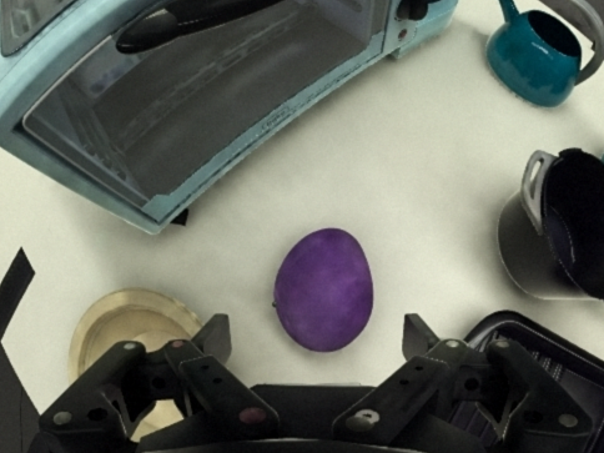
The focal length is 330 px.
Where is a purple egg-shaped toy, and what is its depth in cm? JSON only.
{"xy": [311, 300], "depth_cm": 19.4}
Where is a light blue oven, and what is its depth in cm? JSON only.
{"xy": [303, 0], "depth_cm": 15.7}
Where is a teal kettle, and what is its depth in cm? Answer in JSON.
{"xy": [535, 45], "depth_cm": 24.6}
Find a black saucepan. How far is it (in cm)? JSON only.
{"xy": [563, 221], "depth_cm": 26.5}
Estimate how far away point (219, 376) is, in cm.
7.9
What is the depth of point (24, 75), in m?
0.077
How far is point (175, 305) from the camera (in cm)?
21.8
